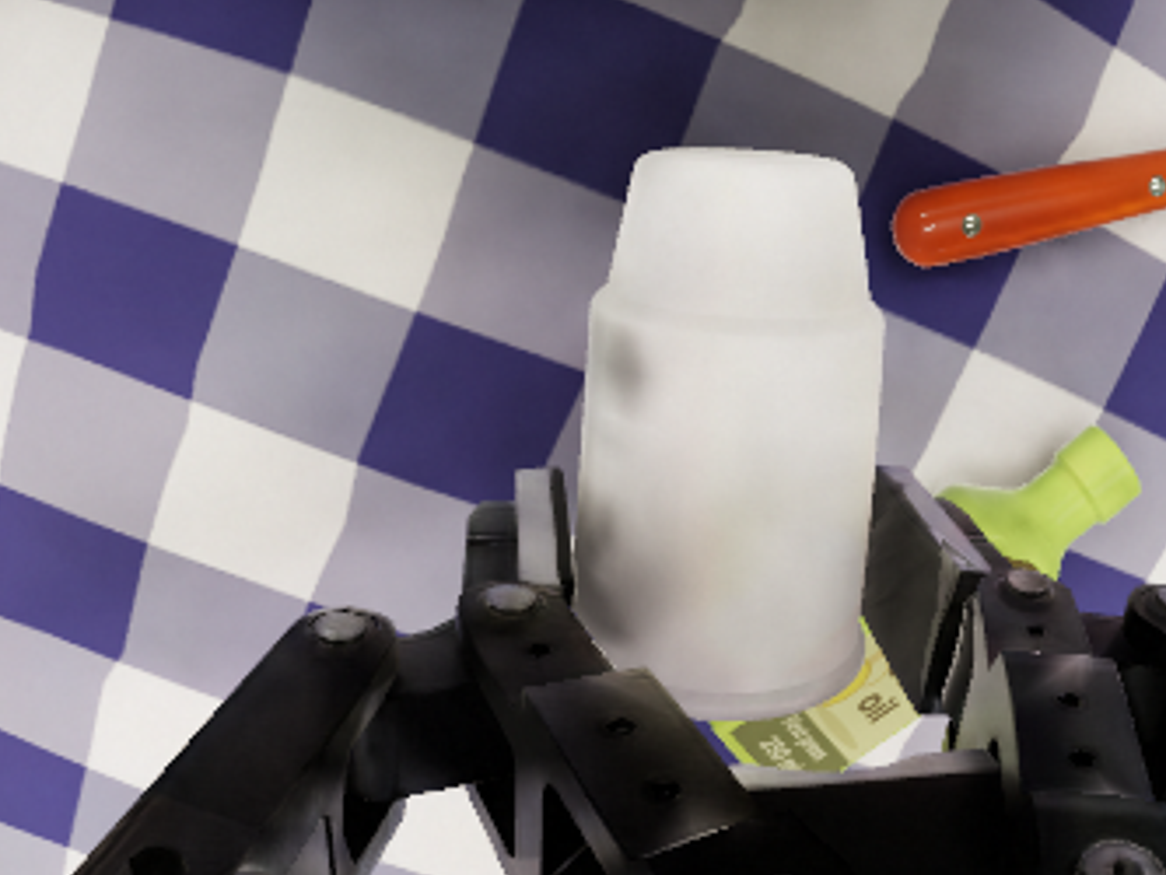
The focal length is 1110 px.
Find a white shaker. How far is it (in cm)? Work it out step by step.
Pixel: (754, 544)
Opposite edges: (711, 720), (747, 150)
Size in the image = sqrt((747 - 711)^2 + (720 - 150)^2) = 571 px
Actual size: about 7.2 cm
Depth = focal length * actual size / size in the image = 1110 * 7.2 / 571 = 14.0 cm
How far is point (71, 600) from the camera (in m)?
0.281
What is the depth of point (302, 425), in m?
0.263
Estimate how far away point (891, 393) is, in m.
0.256
